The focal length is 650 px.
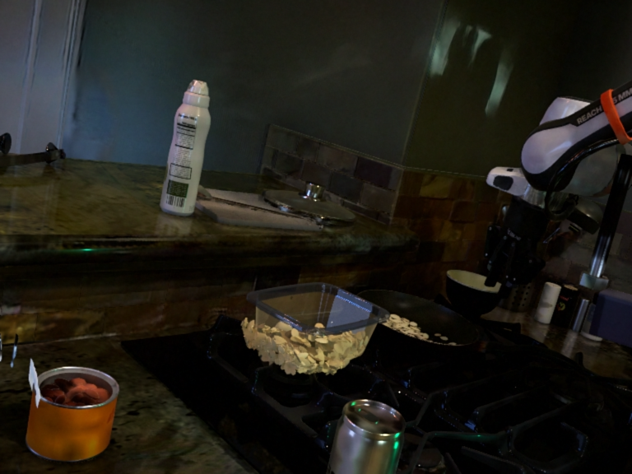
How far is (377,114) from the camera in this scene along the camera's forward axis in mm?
1357

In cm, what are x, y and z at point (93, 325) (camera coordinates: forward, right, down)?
(92.2, -31.4, 12.5)

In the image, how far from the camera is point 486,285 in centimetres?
118.0

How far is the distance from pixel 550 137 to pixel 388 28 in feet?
1.768

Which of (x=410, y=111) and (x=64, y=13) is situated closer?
(x=410, y=111)

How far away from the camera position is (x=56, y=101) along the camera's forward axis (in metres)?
2.380

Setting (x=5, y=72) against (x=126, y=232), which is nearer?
(x=126, y=232)

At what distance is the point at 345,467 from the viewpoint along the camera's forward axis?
53.8 centimetres

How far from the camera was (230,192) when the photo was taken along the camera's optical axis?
1236 mm

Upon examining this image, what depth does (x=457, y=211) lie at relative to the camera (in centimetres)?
146.4

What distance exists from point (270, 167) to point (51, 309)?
80.2 centimetres

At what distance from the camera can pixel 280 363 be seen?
0.832 meters

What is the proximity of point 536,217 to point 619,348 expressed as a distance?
578mm

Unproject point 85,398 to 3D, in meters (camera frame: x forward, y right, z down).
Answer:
(0.666, -0.234, 0.165)

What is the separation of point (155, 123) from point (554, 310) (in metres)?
1.239

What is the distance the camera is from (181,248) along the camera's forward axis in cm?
89.3

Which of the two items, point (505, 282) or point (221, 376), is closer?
point (221, 376)
